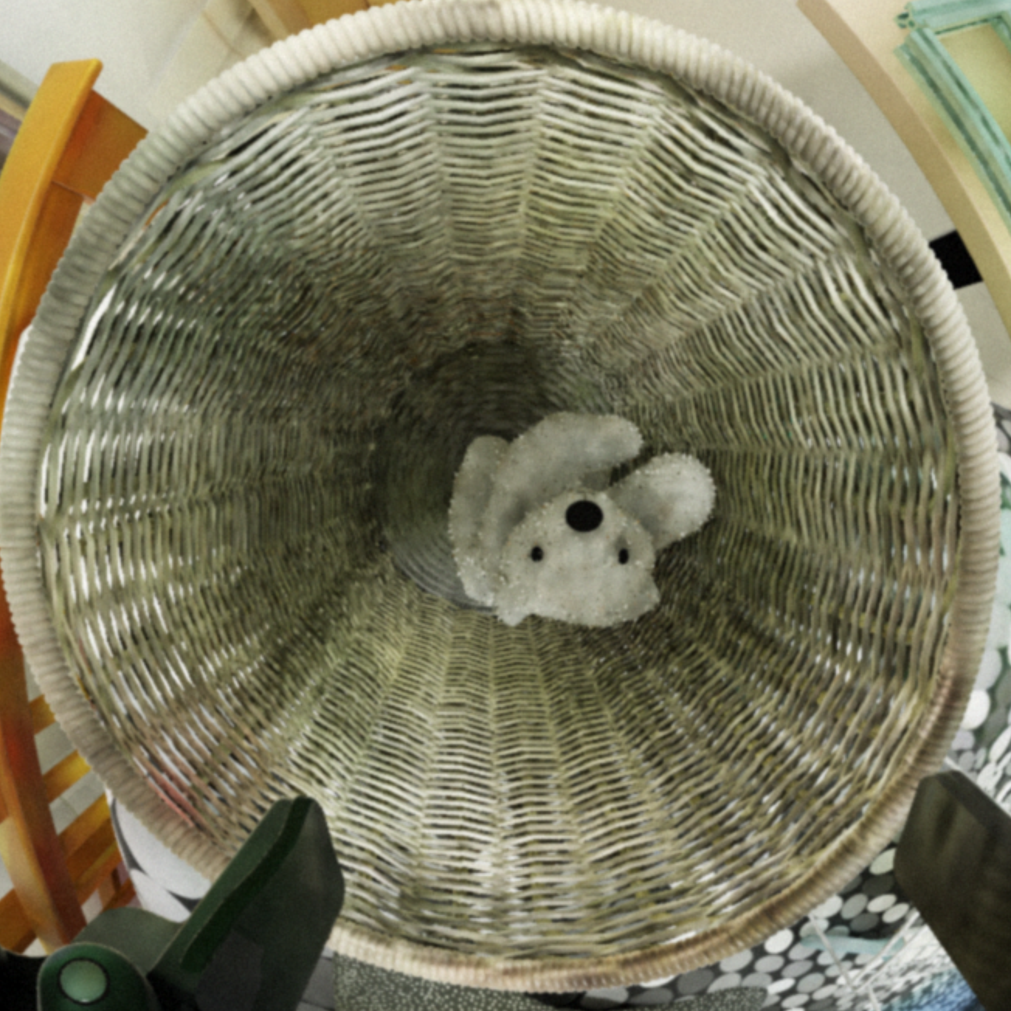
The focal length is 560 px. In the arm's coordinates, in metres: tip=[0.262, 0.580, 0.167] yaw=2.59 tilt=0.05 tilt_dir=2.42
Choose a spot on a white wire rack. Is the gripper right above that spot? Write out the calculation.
White wire rack: at (1000, 794)
Going straight down, the gripper lands at: (574, 576)
Error right in the image ~ 0.314 m
Error up in the image ~ -0.205 m
Image right, in the arm's axes = (cos(yaw), sin(yaw)) = (cos(2.59), sin(2.59)) = (-0.852, 0.524)
Image up, in the arm's axes = (-sin(yaw), cos(yaw)) = (-0.524, -0.852)
Move = error right * image right + error up * image up = 0.314 * (-0.852, 0.524) + (-0.205) * (-0.524, -0.852) = (-0.160, 0.339) m
Goal = tip + move = (0.262, 0.580) + (-0.160, 0.339) = (0.102, 0.919) m
Distance to move = sqrt((-0.160)**2 + 0.339**2) = 0.375 m
Lined up (within 0.02 m)? 0.375 >= 0.02, so no
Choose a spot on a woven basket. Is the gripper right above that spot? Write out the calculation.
Woven basket: at (610, 295)
Going straight down, the gripper lands at: (574, 576)
Error right in the image ~ 0.017 m
Error up in the image ~ 0.122 m
Image right, in the arm's axes = (cos(yaw), sin(yaw)) = (cos(2.59), sin(2.59)) = (-0.852, 0.524)
Image up, in the arm's axes = (-sin(yaw), cos(yaw)) = (-0.524, -0.852)
Move = error right * image right + error up * image up = 0.017 * (-0.852, 0.524) + 0.122 * (-0.524, -0.852) = (-0.078, -0.095) m
Goal = tip + move = (0.262, 0.580) + (-0.078, -0.095) = (0.184, 0.485) m
Distance to move = sqrt((-0.078)**2 + (-0.095)**2) = 0.123 m
Lined up (within 0.02 m)? 0.123 >= 0.02, so no
